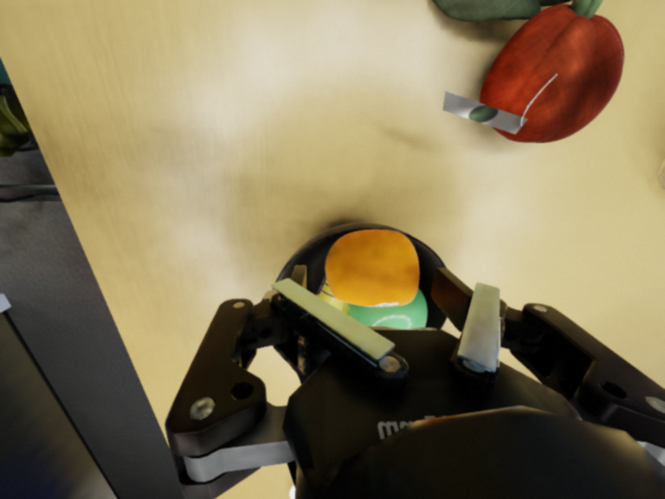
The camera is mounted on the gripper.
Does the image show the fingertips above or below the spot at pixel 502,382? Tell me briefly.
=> The fingertips appear above the spot at pixel 502,382 in the image.
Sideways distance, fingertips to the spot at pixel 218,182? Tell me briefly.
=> 13.0 cm to the left, more or less.
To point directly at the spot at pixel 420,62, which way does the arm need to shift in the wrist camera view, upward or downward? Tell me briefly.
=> Shift up.
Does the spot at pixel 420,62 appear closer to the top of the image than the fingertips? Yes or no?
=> Yes.
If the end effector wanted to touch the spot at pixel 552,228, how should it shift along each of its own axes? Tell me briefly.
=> Go 22.5 cm to the right, 0.3 cm up and 9.9 cm forward.
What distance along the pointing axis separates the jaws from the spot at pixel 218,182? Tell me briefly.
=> About 9.3 cm, forward only.
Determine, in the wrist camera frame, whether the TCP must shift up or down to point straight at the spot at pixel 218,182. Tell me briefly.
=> Shift up.
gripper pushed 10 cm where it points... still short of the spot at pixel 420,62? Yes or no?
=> no
